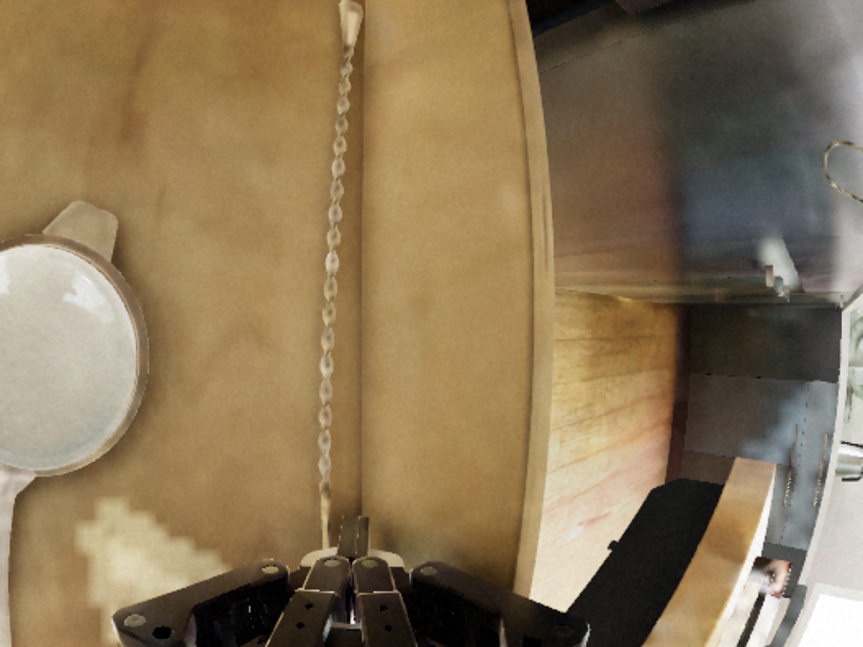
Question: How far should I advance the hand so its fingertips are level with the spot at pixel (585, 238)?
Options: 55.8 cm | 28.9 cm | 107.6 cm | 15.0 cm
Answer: 28.9 cm

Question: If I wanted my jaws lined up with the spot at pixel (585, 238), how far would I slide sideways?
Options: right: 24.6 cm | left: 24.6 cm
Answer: right: 24.6 cm

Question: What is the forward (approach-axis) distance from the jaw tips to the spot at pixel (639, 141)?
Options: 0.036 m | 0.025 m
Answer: 0.025 m

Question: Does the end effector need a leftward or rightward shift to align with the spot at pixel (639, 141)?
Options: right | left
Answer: right

